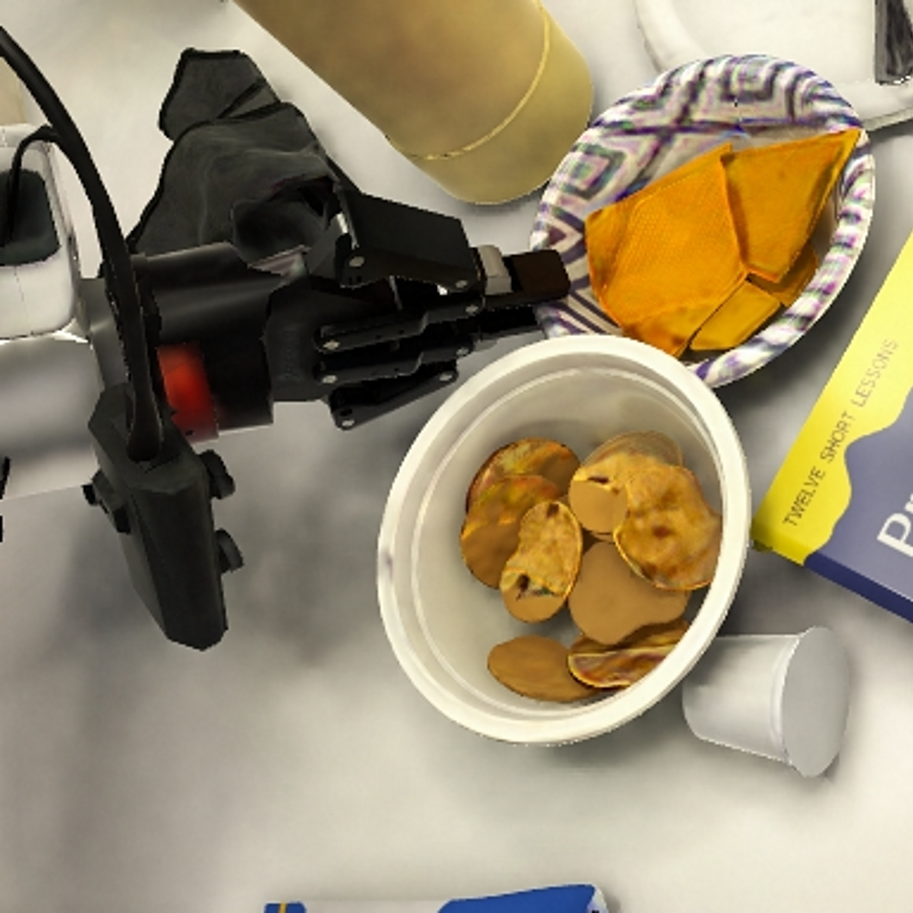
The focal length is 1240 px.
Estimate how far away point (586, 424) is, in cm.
51.0
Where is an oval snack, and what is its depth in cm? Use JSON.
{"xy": [550, 562], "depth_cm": 49.2}
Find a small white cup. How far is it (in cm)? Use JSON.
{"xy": [757, 695], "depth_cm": 41.3}
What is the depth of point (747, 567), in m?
0.48
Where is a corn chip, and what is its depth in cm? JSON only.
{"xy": [735, 324], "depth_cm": 49.2}
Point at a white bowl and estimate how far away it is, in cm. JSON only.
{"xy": [586, 414], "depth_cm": 50.5}
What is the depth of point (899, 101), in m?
0.50
